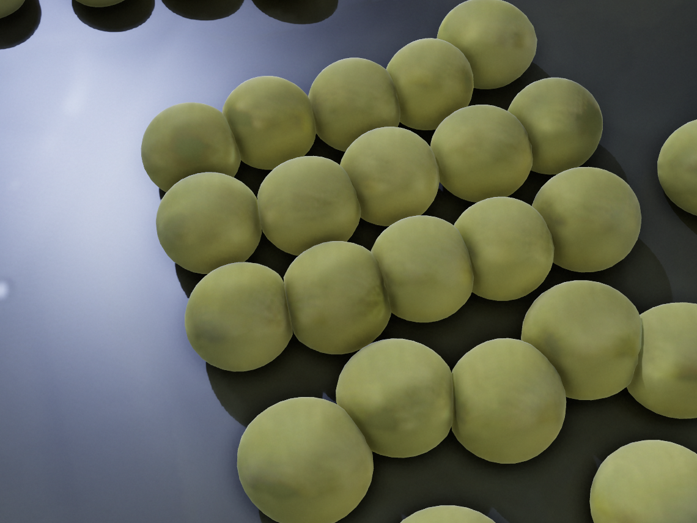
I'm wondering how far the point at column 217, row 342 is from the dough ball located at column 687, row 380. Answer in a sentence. The actual distance between the dough ball located at column 687, row 380 and the point at column 217, row 342 is close to 4.8 inches.
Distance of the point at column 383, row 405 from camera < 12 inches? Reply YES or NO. YES
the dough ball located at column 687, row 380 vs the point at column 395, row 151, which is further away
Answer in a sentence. Of the dough ball located at column 687, row 380 and the point at column 395, row 151, the one sitting further away is the point at column 395, row 151.
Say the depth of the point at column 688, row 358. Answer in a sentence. From where the picture was taken, the point at column 688, row 358 is about 7.2 inches away.
